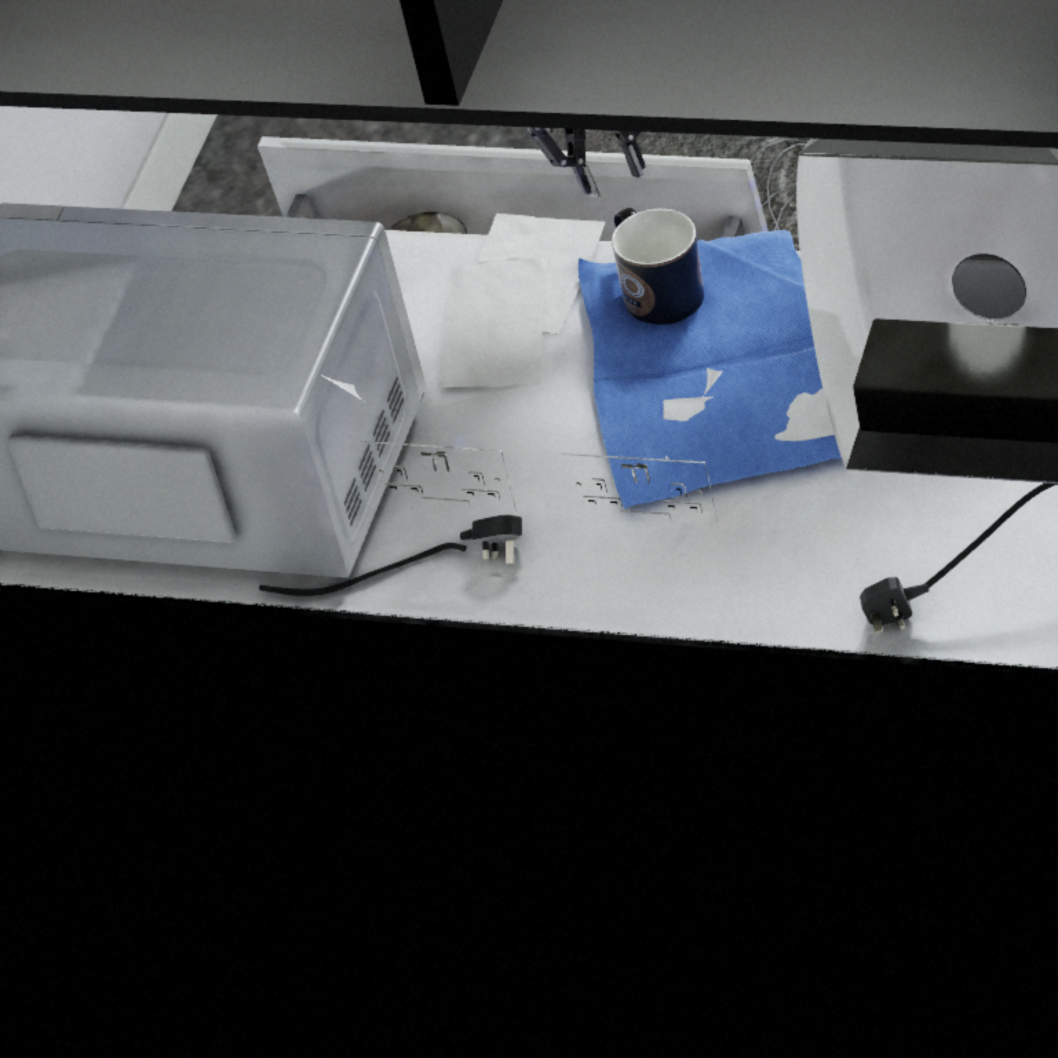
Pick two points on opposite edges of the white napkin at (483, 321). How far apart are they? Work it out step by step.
Physical size ≈ 10.9 cm
Endpoints: (446, 319), (542, 325)
Size in the image = sqrt((542 - 446)^2 + (325 - 319)^2) = 96 px
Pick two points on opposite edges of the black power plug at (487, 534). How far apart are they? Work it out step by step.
Physical size ≈ 5.3 cm
Endpoints: (464, 530), (515, 540)
Size in the image = sqrt((515 - 464)^2 + (540 - 530)^2) = 52 px
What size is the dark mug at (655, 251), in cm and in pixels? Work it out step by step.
Physical size ≈ 12.4 cm
Endpoints: (649, 209), (666, 323)
Size in the image = sqrt((666 - 649)^2 + (323 - 209)^2) = 115 px
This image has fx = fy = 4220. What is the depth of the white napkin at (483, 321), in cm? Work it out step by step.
Depth = focal length * physical size / size in the image = 4220 * 10.9 / 96 = 479.1 cm
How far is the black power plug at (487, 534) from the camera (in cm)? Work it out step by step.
Depth = focal length * physical size / size in the image = 4220 * 5.3 / 52 = 430.1 cm
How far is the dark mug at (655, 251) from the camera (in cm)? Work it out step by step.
Depth = focal length * physical size / size in the image = 4220 * 12.4 / 115 = 455.0 cm
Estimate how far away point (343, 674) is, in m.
4.37
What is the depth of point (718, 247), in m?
4.58
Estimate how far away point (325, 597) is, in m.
4.33
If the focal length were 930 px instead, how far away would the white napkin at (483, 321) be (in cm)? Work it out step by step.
Depth = focal length * physical size / size in the image = 930 * 10.9 / 96 = 105.6 cm
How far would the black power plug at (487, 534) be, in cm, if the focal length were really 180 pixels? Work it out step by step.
Depth = focal length * physical size / size in the image = 180 * 5.3 / 52 = 18.3 cm
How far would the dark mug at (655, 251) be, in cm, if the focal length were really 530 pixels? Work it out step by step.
Depth = focal length * physical size / size in the image = 530 * 12.4 / 115 = 57.1 cm
